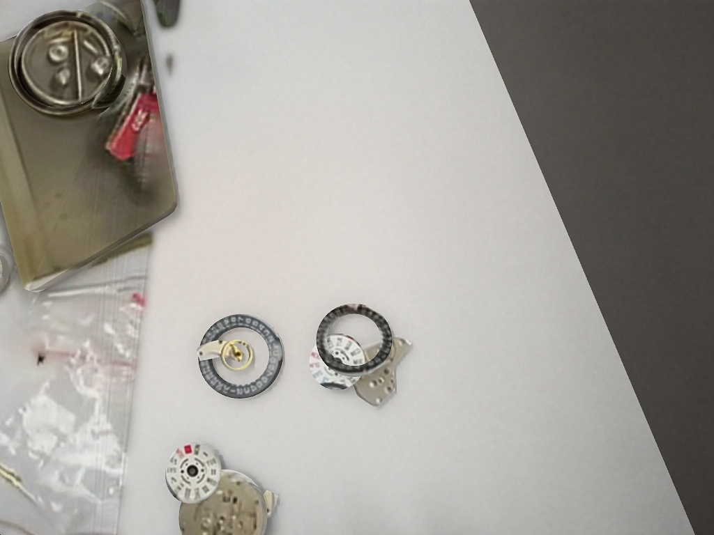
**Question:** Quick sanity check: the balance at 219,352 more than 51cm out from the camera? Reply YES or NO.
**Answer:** NO

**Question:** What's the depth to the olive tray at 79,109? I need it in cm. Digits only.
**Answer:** 22.0

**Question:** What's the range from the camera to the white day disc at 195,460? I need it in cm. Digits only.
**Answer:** 21.5

